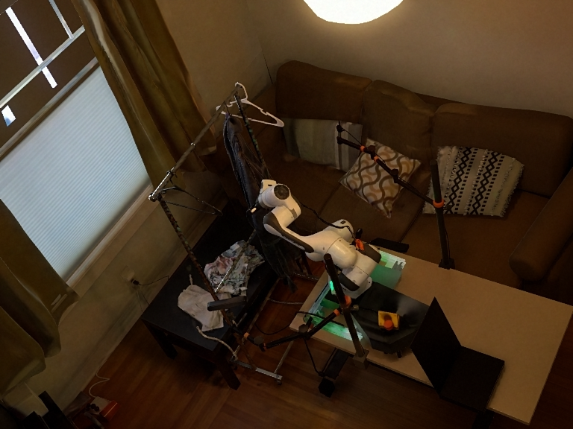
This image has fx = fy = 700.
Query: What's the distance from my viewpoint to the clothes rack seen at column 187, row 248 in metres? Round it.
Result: 3.3
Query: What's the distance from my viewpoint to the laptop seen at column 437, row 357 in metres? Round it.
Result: 3.0
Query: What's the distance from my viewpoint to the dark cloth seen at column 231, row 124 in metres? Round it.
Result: 3.3
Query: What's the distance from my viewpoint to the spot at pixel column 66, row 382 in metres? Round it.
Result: 4.3
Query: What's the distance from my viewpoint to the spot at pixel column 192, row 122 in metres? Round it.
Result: 4.3
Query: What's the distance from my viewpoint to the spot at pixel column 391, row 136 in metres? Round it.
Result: 4.3
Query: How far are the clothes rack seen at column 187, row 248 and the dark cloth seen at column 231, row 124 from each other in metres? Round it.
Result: 0.6
